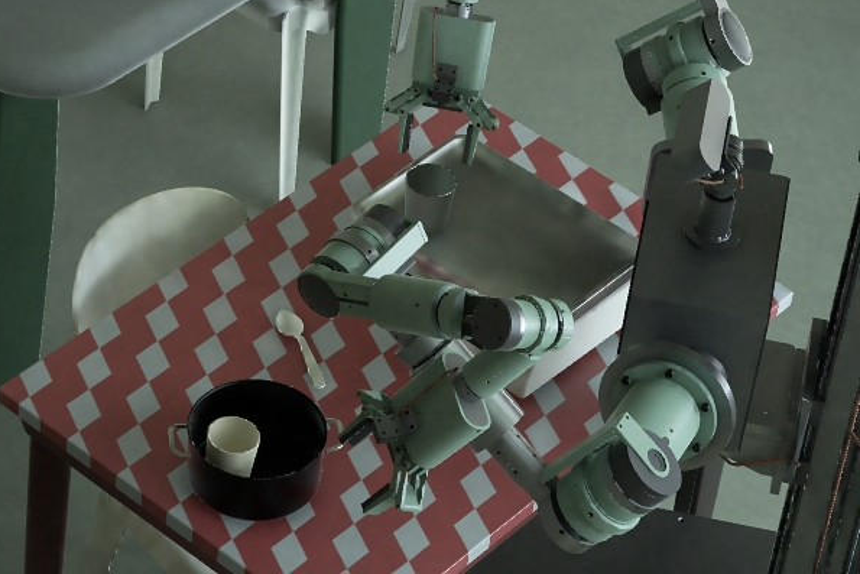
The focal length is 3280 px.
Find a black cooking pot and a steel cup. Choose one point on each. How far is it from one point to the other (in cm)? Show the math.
Black cooking pot: pixel (250, 499), depth ≈ 403.7 cm
Steel cup: pixel (432, 188), depth ≈ 436.0 cm
Gap across the image ≈ 45.3 cm
Depth gap = 436.0 - 403.7 = 32.3 cm
Straight-line distance = √(gap across the image² + depth gap²) = √(45.3² + 32.3²) = 55.6 cm
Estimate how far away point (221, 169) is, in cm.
571.7
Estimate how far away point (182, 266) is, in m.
4.417
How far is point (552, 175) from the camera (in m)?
4.616
